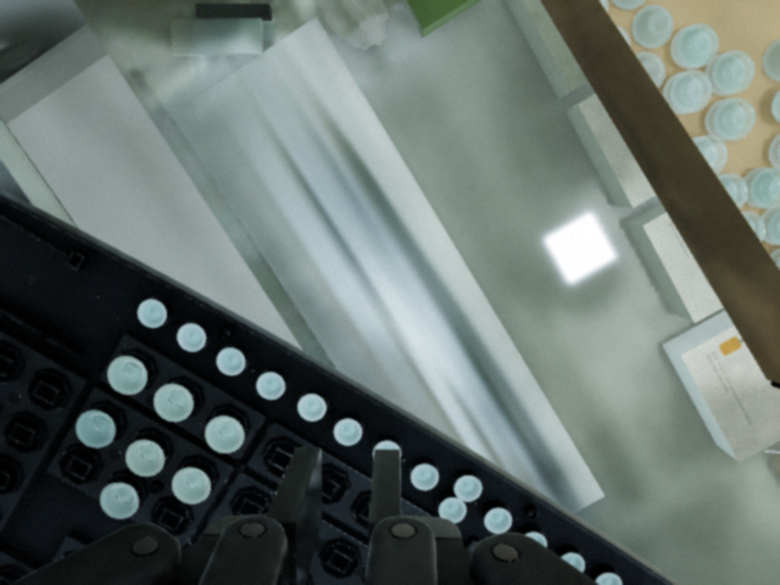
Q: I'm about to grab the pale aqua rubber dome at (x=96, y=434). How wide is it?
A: 13 mm
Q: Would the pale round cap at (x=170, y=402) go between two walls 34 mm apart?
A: yes
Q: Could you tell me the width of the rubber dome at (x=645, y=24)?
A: 13 mm
